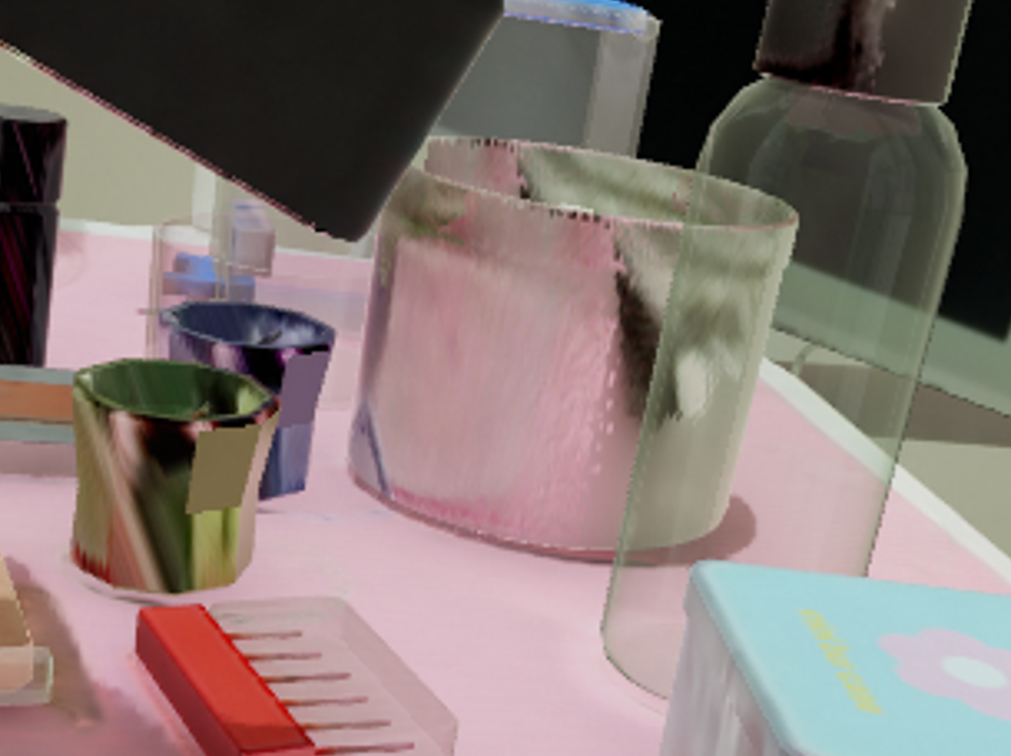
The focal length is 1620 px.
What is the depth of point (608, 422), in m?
0.274
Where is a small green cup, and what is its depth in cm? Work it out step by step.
Location: (193, 479)
Opposite edges: (76, 475), (261, 479)
Apparent size = √((261 - 76)² + (479 - 475)²) = 185 px
Physical size ≈ 2.7 cm
Distance from the camera = focal length · physical size / apparent size = 1620 · 2.7 / 185 = 23.6 cm
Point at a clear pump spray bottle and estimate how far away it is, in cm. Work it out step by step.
Location: (803, 273)
Opposite edges: (653, 372), (907, 425)
Apparent size = √((907 - 653)² + (425 - 372)²) = 259 px
Physical size ≈ 3.5 cm
Distance from the camera = focal length · physical size / apparent size = 1620 · 3.5 / 259 = 21.9 cm
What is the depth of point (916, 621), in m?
0.181
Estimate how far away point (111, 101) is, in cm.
11.5
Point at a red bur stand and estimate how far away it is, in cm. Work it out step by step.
Location: (283, 674)
Opposite edges: (172, 706), (426, 686)
Apparent size = √((426 - 172)² + (706 - 686)²) = 255 px
Physical size ≈ 3.3 cm
Distance from the camera = focal length · physical size / apparent size = 1620 · 3.3 / 255 = 21.0 cm
